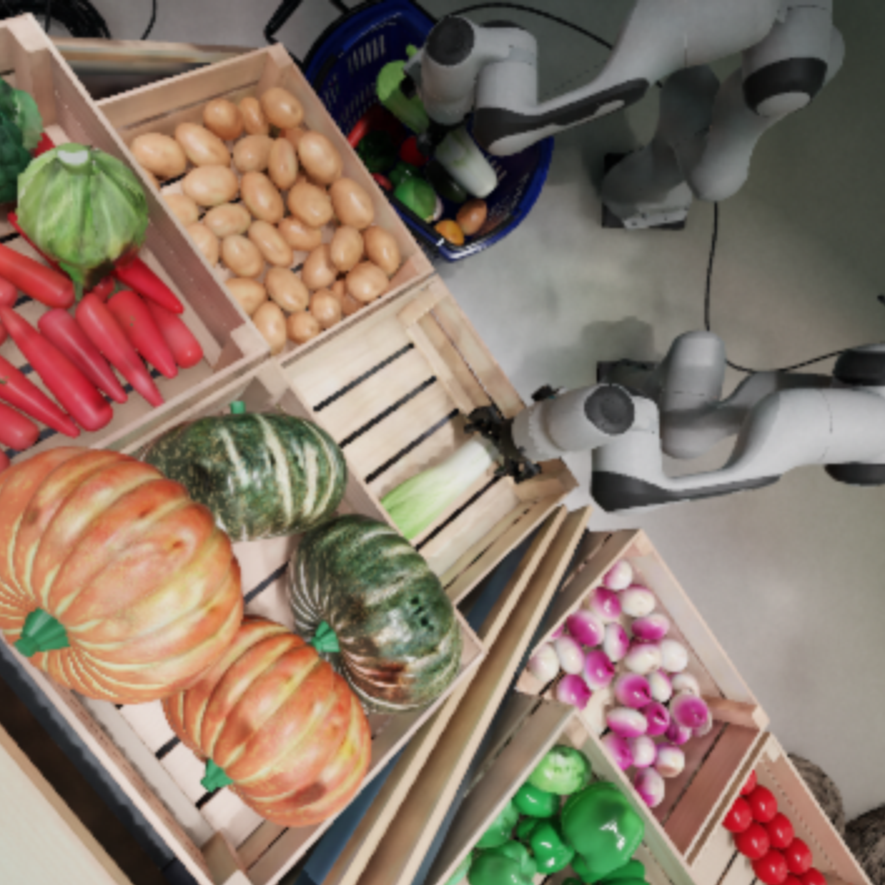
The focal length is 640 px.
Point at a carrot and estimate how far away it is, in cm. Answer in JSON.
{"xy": [23, 269], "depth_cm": 71.3}
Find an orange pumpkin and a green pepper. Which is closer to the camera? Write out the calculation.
Orange pumpkin: at (66, 577), depth ≈ 44.6 cm
Green pepper: at (595, 818), depth ≈ 75.9 cm
Depths: 44.6 < 75.9
Closer to the camera: orange pumpkin
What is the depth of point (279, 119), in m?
1.033
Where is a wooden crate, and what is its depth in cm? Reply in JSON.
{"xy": [718, 778], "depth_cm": 112.2}
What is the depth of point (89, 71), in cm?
85.1
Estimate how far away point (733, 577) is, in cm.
168.2
